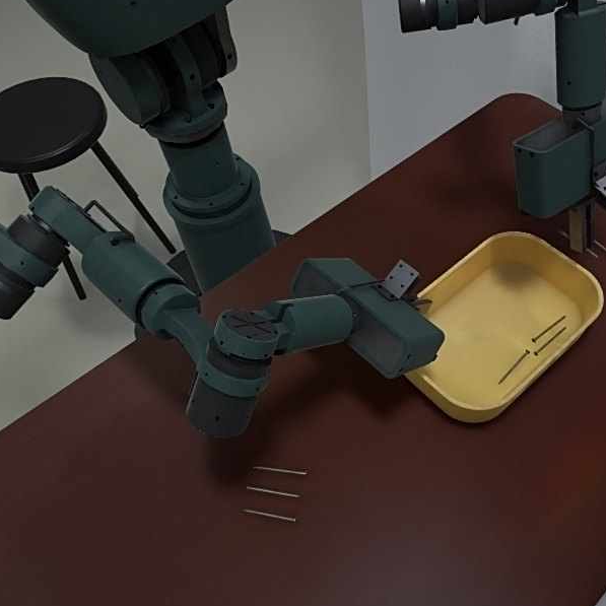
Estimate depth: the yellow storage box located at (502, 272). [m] 0.794 meters
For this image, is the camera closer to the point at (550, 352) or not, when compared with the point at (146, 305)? No
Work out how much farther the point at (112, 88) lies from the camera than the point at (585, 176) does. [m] 0.240 meters
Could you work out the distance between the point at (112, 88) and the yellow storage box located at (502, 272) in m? 0.563 meters
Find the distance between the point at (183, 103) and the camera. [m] 0.876 meters
